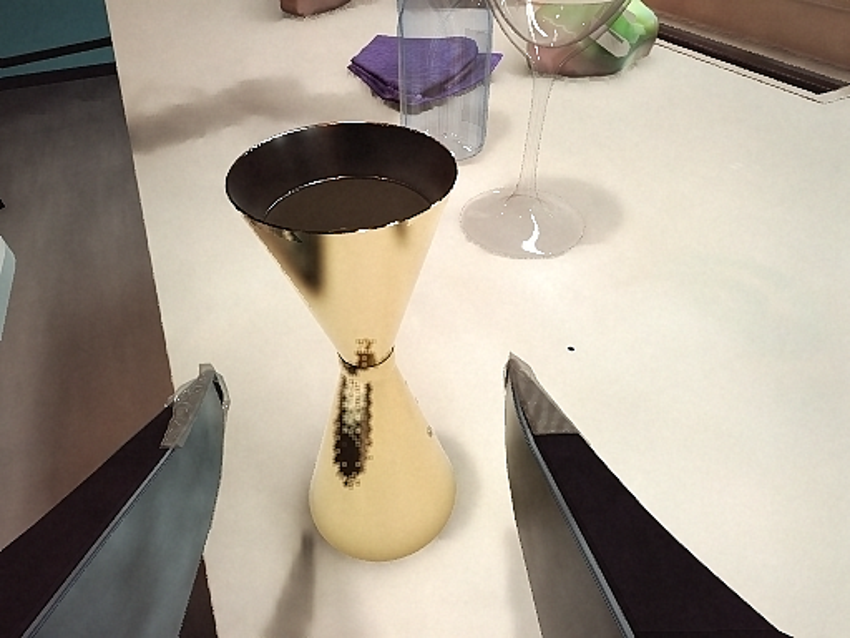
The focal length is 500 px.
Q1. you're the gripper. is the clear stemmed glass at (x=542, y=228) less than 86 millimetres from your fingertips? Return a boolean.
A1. False

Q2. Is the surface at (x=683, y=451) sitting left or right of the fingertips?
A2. Right.

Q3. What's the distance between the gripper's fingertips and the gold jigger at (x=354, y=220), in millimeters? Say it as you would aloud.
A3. Thirty-seven millimetres.

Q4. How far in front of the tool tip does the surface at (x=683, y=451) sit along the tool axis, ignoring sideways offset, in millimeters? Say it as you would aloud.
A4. Thirty-eight millimetres.

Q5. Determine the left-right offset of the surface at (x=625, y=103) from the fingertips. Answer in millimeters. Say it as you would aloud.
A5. Two hundred three millimetres right.

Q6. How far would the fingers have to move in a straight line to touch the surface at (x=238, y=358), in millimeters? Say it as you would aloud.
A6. One hundred thirty-six millimetres.

